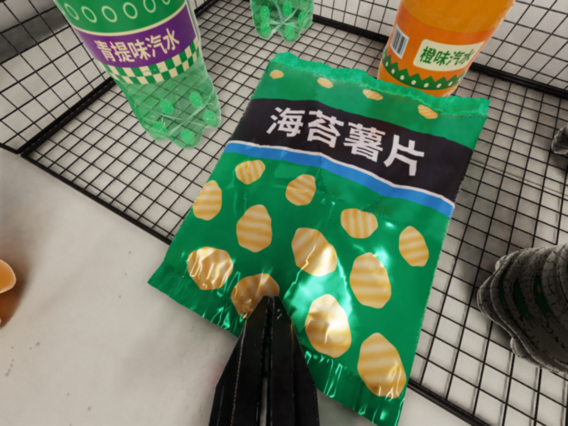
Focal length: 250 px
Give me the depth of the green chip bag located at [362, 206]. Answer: 131 millimetres
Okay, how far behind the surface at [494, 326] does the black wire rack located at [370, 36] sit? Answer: 108 millimetres
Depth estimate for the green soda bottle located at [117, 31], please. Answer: 110 millimetres
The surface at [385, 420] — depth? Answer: 114 millimetres
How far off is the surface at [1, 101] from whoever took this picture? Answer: 216 millimetres
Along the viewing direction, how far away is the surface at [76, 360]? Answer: 132 millimetres
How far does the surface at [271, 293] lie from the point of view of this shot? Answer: 124 millimetres
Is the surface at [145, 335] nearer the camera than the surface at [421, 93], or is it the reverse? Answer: the surface at [145, 335]
